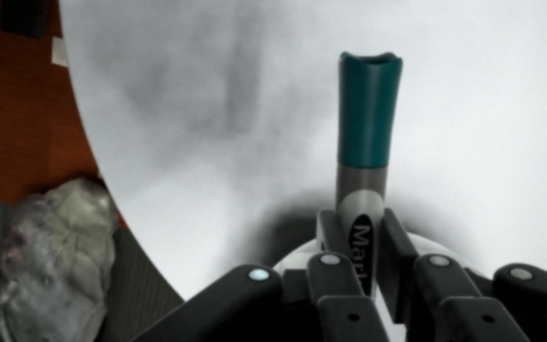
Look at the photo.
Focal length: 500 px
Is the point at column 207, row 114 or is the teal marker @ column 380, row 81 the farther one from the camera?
The point at column 207, row 114 sits farther back.

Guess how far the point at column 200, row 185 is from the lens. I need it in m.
Approximately 0.304 meters.

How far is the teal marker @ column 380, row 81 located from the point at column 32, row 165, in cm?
Looks like 109.3 centimeters.

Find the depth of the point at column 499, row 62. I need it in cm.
Depth: 27.8 centimeters.

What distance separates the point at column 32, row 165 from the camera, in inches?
Around 42.6 inches.

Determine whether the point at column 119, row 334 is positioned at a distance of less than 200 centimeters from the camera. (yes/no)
yes

